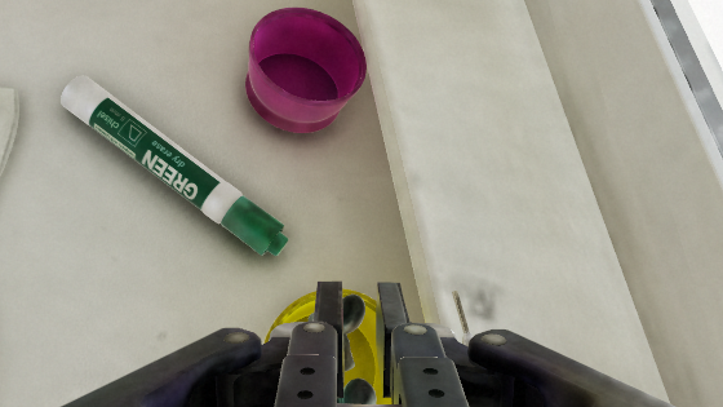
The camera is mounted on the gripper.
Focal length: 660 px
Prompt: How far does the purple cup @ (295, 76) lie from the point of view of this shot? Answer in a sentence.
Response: Looking through the camera, the purple cup @ (295, 76) is about 356 mm away.

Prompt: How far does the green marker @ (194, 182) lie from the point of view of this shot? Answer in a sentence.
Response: Looking through the camera, the green marker @ (194, 182) is about 293 mm away.

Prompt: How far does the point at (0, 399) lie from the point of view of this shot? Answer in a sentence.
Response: Looking through the camera, the point at (0, 399) is about 245 mm away.

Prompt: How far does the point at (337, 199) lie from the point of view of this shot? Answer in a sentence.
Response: Looking through the camera, the point at (337, 199) is about 335 mm away.

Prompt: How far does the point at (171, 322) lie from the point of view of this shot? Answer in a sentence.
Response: Looking through the camera, the point at (171, 322) is about 279 mm away.

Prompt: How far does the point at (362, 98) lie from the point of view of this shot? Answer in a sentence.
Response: Looking through the camera, the point at (362, 98) is about 371 mm away.

